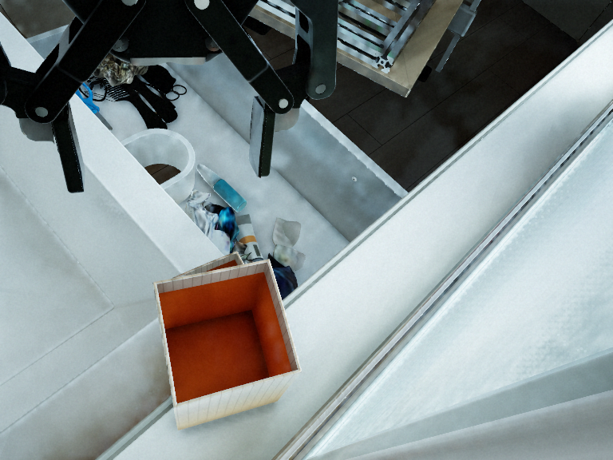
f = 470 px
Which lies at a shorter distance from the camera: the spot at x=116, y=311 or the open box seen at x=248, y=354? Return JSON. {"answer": "open box seen at x=248, y=354"}
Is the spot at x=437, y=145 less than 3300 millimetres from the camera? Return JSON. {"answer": true}
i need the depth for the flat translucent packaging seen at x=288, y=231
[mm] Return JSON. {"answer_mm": 858}
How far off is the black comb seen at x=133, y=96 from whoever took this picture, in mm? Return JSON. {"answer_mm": 930}
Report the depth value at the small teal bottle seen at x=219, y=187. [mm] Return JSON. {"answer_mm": 845}
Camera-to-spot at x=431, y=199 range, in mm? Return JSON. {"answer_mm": 456}
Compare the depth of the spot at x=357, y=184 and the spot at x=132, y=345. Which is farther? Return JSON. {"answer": "spot at x=357, y=184"}
